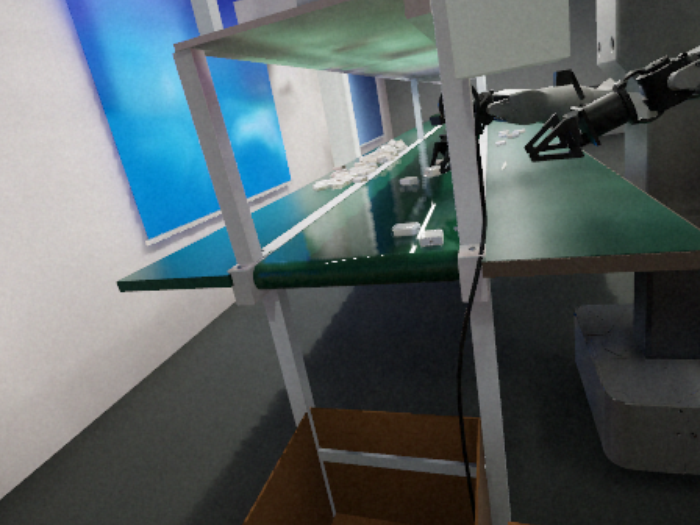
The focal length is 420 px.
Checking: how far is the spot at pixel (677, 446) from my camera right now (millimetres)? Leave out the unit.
983

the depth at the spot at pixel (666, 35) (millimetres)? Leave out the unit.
839

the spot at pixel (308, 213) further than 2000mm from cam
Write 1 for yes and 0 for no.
0

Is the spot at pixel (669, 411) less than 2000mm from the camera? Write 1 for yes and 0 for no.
1

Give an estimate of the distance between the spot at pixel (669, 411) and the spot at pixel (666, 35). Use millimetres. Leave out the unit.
798

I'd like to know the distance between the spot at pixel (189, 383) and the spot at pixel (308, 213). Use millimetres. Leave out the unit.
1099

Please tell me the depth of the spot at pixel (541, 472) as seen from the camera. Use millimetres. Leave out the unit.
1156

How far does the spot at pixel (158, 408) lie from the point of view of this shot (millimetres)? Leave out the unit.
1751

